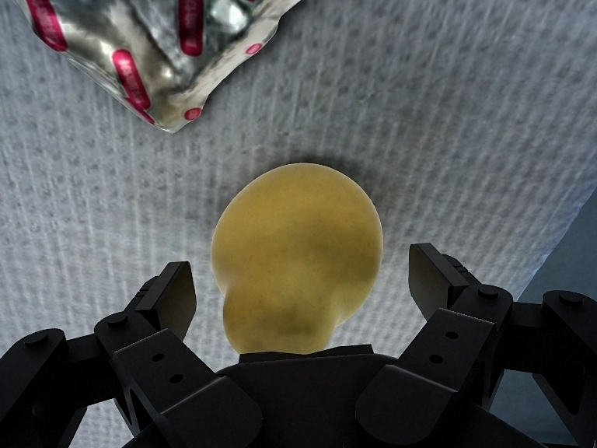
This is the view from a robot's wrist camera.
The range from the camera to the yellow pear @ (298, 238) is 13.4 cm.
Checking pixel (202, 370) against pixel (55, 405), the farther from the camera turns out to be pixel (55, 405).
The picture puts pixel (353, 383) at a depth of 7.6 cm.
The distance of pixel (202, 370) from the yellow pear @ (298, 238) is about 6.7 cm.
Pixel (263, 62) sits 15.5 cm from the camera.
